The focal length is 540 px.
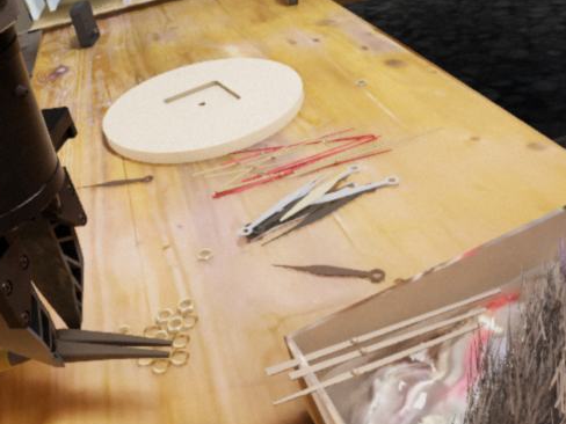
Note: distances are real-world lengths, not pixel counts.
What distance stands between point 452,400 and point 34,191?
0.184 m

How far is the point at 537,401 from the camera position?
0.507 feet

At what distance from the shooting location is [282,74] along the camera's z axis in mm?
571

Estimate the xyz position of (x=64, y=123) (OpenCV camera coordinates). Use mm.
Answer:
(-109, -44, 260)

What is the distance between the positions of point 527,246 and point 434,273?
5.6 cm

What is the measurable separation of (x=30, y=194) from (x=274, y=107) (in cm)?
34.0

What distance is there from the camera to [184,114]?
0.542 metres

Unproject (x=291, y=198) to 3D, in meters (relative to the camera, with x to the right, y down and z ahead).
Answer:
(0.006, -0.010, 0.405)

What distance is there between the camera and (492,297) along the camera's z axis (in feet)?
0.886

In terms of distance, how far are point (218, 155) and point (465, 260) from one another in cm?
26.1

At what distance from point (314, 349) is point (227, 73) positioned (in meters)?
0.414

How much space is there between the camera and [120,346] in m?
0.265

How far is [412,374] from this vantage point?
0.238 metres

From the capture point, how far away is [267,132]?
1.606ft

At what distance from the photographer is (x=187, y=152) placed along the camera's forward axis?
470mm

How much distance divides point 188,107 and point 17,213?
0.376 metres

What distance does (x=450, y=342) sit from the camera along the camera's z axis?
247 mm

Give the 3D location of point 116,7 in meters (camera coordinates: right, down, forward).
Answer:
(-0.287, -0.352, 0.911)
